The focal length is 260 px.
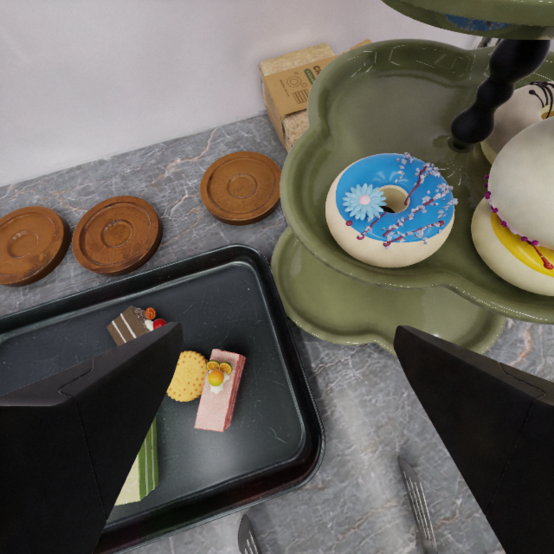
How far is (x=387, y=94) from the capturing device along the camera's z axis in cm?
21.1

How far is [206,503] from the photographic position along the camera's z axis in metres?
0.227

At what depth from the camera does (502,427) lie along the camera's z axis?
63 mm

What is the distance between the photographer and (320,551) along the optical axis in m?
0.222

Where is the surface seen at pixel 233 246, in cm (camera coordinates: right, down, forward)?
(-4.9, -3.5, 29.8)

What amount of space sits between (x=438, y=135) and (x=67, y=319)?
40.4 cm

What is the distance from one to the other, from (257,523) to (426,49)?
41.9 cm

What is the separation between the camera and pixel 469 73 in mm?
206

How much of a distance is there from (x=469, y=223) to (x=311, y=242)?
0.335 feet

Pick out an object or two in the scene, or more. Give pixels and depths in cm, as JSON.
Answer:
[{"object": "pink cake slice", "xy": [227, 375], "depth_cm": 23.8}, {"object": "brown coaster", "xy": [48, 242], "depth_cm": 33.4}]

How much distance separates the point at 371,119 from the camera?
0.204 metres

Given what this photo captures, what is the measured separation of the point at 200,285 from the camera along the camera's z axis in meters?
0.307

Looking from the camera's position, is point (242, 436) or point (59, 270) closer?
point (242, 436)

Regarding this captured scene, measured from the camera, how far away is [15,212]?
0.349 meters

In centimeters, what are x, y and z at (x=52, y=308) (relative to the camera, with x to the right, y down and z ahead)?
(-24.9, 3.5, 29.3)

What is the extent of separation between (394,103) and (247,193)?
0.628ft

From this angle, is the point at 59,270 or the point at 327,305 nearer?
the point at 327,305

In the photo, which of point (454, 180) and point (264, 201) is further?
point (264, 201)
